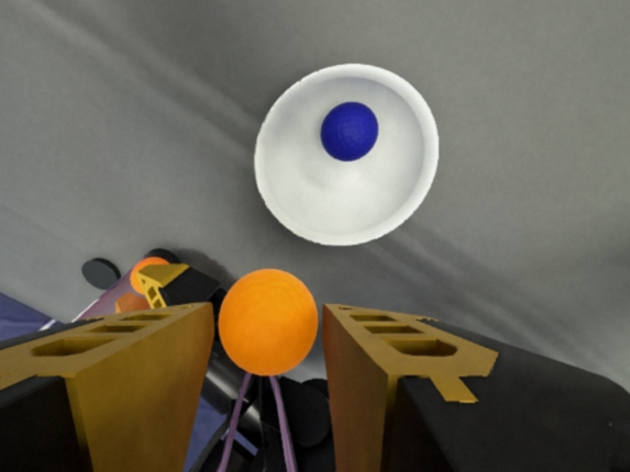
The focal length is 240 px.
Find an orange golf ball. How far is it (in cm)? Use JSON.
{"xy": [269, 318], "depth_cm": 7.9}
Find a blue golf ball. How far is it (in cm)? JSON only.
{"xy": [344, 131], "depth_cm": 15.1}
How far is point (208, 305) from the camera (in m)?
0.085
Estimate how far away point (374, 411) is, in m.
0.034
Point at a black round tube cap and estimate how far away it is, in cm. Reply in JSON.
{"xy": [101, 274], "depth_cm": 27.8}
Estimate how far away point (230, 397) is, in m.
0.210
